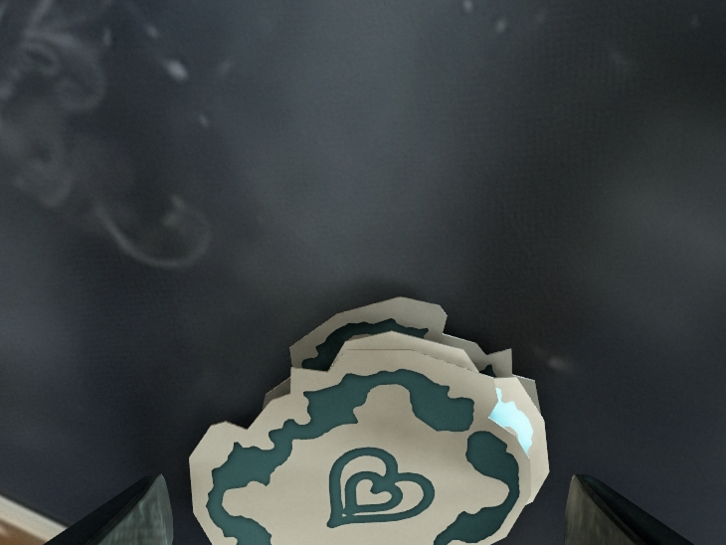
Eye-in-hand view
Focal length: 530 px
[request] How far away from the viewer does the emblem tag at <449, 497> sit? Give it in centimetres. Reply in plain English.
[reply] The emblem tag at <449, 497> has a depth from the camera of 10.3 centimetres.
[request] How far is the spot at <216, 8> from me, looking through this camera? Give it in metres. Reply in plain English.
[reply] The camera is separated from the spot at <216, 8> by 0.078 metres.
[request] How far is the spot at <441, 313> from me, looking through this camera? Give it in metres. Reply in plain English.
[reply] The spot at <441, 313> sits 0.094 metres from the camera.
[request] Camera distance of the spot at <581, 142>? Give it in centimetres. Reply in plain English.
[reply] The spot at <581, 142> lies at roughly 8.6 centimetres from the camera.
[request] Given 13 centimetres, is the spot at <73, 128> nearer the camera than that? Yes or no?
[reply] Yes.
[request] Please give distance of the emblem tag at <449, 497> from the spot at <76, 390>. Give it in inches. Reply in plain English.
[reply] As the crow flies, the emblem tag at <449, 497> to the spot at <76, 390> is 3.0 inches.
